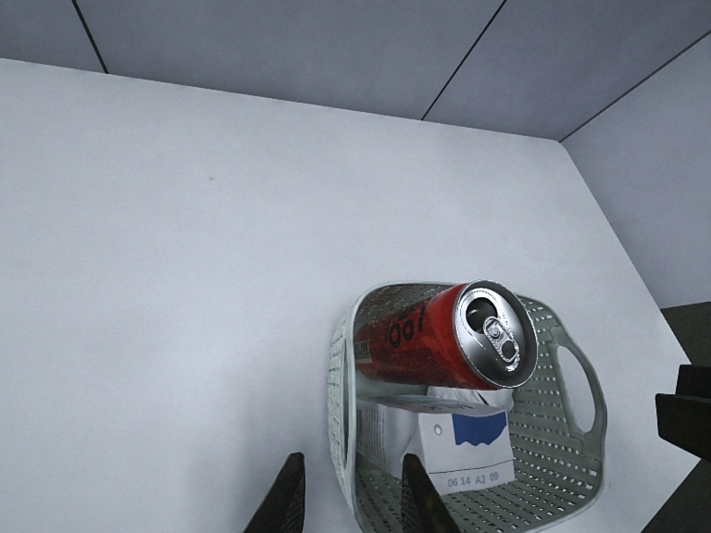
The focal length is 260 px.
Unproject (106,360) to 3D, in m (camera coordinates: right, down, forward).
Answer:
(-0.180, 0.068, 0.187)

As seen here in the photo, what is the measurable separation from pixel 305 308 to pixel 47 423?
7.15 inches

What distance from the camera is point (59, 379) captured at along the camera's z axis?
0.575 ft

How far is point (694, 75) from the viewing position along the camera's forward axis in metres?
0.423

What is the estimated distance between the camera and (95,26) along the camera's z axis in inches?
9.09

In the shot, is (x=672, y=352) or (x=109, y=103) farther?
(x=672, y=352)

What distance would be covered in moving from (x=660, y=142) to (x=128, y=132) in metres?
0.801

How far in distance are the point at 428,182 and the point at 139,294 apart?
36.1 centimetres

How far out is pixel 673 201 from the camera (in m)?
0.458

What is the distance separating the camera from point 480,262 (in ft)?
1.185

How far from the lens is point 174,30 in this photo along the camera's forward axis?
24.7cm

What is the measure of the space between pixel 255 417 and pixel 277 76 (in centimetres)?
36.3

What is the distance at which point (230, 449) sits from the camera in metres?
0.194

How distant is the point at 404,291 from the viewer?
0.682 feet

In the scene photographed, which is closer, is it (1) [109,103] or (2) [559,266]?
(1) [109,103]

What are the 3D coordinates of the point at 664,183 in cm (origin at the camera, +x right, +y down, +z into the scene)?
(55.5, -14.9, 46.6)

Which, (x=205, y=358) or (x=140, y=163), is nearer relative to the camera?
(x=205, y=358)
